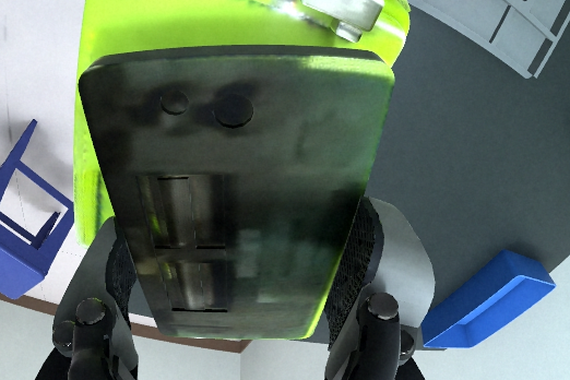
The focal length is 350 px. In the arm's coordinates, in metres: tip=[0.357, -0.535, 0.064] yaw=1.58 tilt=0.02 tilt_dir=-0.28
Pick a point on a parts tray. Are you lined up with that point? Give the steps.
Parts tray: pixel (519, 273)
Where the gripper would land: (237, 175)
Offset right in the picture: about 0.330 m
Offset up in the picture: about -0.181 m
Picture right, in the arm's axes = (cos(yaw), sin(yaw)) = (cos(1.58), sin(1.58)) = (-0.009, 1.000)
Picture up, in the arm's axes = (-sin(yaw), cos(yaw)) = (-1.000, -0.009)
Move = offset right * picture right + offset up * picture up = 0.330 * (-0.009, 1.000) + (-0.181) * (-1.000, -0.009) = (0.178, 0.332) m
New position = tip + move = (0.357, -0.535) + (0.178, 0.332) = (0.535, -0.203) m
Distance to move = sqrt(0.178^2 + 0.332^2) = 0.377 m
Lined up (within 0.02 m)? 0.377 >= 0.02, so no
